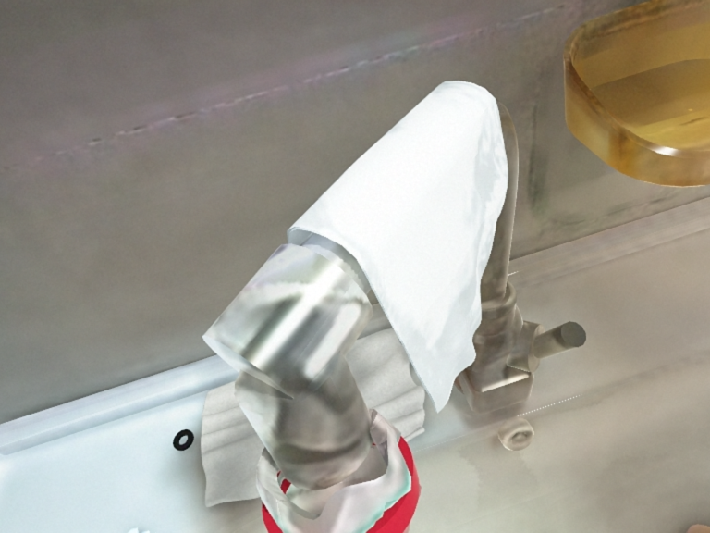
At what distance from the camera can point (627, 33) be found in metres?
0.253

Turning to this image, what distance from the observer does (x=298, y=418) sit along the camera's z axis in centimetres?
9.0

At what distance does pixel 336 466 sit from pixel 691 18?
325mm

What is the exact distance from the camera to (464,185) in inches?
5.23

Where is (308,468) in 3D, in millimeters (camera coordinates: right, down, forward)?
(-11, 46, 98)

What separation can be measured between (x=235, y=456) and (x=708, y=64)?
40.8 cm

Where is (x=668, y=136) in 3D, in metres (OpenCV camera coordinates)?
(0.166, -0.069, 0.224)

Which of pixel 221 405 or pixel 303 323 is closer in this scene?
pixel 303 323

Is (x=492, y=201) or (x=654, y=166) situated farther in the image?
(x=654, y=166)

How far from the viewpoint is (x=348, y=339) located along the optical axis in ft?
0.327

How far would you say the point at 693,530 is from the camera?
0.324 m

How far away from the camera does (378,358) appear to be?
35.0cm

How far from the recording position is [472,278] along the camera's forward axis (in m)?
0.144

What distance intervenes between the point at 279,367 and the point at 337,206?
0.138 ft

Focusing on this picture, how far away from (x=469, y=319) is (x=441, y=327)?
1.07 inches

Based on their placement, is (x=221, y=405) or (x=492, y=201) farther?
(x=221, y=405)

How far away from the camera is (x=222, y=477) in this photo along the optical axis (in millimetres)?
310
